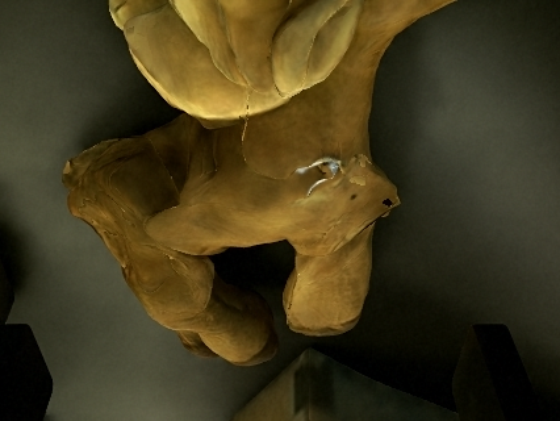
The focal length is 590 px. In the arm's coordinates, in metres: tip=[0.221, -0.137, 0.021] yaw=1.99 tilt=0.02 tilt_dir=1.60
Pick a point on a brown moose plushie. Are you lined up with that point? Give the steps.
Brown moose plushie: at (225, 167)
Going straight down, the gripper lands at: (256, 162)
Gap right in the picture ~ -0.010 m
Gap up in the picture ~ -0.004 m
Picture right, in the arm's axes = (cos(yaw), sin(yaw)) = (cos(1.99), sin(1.99)) = (-0.407, 0.913)
Picture up, in the arm's axes = (-sin(yaw), cos(yaw)) = (-0.913, -0.407)
Move = gap right * picture right + gap up * picture up = -0.010 * (-0.407, 0.913) + (-0.004) * (-0.913, -0.407) = (0.008, -0.008) m
Target = tip + move = (0.221, -0.137) + (0.008, -0.008) = (0.229, -0.145) m
Length of the move = sqrt(0.008**2 + (-0.008)**2) = 0.011 m
Lined up (within 0.02 m)? 0.011 < 0.02, so yes
